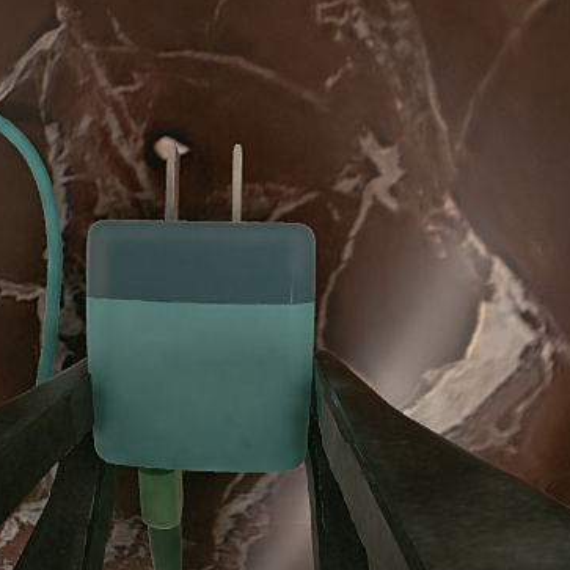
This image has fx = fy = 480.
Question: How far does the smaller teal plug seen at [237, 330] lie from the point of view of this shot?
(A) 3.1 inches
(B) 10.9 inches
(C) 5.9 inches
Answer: A

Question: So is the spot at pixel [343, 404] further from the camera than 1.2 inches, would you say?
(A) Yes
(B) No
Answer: A

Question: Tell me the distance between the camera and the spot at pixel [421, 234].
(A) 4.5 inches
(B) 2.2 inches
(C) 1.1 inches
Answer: A

